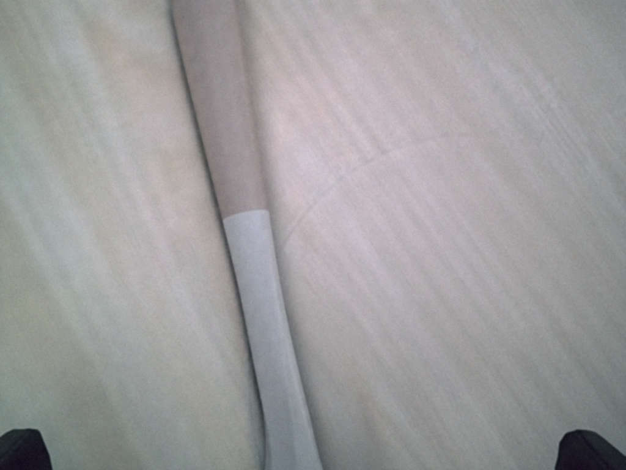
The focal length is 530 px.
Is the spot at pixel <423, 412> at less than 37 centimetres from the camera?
yes
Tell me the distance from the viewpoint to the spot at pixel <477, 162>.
Maybe 19.3 centimetres.
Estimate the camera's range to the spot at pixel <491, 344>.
The spot at pixel <491, 344> sits about 18.0 centimetres away.
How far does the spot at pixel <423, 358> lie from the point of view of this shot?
Around 17.7 centimetres.
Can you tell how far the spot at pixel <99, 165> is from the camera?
The depth is 18.1 centimetres.
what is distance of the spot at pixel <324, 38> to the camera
It's 19.9 centimetres away.
